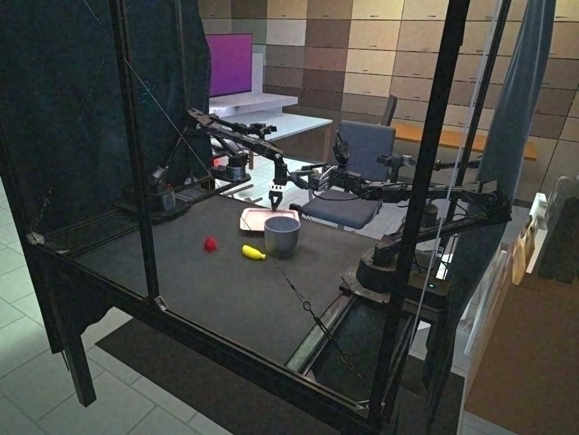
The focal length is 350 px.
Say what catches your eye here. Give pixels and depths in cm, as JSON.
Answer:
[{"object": "grey round bin", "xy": [283, 233], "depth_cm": 114.9}]

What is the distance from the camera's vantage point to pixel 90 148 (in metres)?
1.369

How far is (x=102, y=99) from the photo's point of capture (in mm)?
1389

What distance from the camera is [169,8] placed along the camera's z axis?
149.5 cm

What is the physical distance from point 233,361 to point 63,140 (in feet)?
3.169

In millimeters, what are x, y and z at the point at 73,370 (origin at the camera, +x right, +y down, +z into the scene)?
(-857, 605, 1409)

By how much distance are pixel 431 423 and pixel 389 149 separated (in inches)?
71.48

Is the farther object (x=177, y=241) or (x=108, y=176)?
(x=108, y=176)

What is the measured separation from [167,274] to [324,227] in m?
0.643

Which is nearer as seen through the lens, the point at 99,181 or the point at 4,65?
the point at 4,65

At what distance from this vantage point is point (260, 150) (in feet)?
4.349

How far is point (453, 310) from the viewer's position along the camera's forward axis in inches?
44.13

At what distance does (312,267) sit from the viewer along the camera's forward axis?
1.172m

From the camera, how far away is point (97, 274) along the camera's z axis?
1.047 m

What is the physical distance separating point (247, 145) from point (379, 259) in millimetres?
647

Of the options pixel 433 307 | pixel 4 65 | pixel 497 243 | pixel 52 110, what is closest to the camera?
pixel 497 243

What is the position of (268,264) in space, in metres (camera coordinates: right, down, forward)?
(-0.068, 0.156, 1.171)

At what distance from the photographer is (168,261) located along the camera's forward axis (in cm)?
115.5
